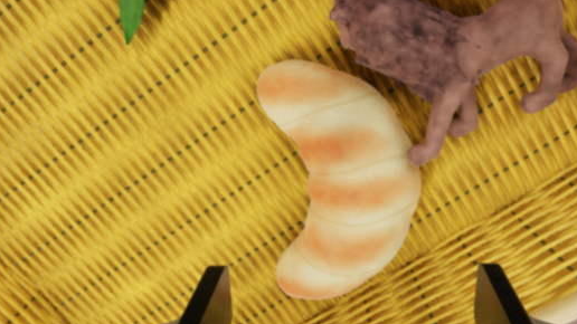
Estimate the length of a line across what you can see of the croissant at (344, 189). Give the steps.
True span: about 10.9 cm
Opposite edges: (331, 68), (355, 289)
Apparent span = sqrt((355 - 331)^2 + (289 - 68)^2) = 222 px
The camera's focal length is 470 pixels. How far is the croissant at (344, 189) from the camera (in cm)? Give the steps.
Depth = focal length * true span / apparent span = 470 * 10.9 / 222 = 23.1 cm
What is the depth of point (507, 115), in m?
0.239
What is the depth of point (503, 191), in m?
0.252
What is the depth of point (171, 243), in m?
0.261
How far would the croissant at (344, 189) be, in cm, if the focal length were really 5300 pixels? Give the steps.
Depth = focal length * true span / apparent span = 5300 * 10.9 / 222 = 260.2 cm
